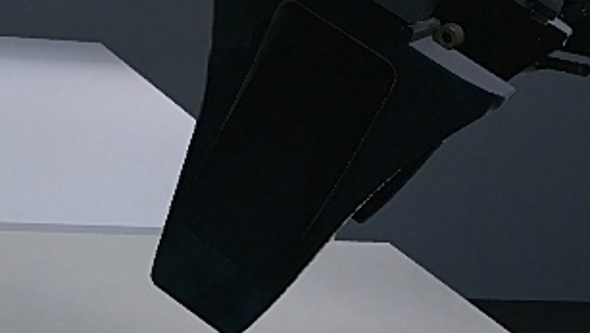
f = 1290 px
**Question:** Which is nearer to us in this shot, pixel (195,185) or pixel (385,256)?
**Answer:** pixel (195,185)

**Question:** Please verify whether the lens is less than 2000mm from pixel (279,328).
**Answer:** yes

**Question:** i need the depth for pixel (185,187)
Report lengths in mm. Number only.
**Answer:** 240

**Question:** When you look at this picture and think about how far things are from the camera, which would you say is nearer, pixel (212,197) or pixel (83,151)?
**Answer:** pixel (212,197)

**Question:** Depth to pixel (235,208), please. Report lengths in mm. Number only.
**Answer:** 239

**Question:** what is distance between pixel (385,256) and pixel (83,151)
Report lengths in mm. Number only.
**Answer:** 430

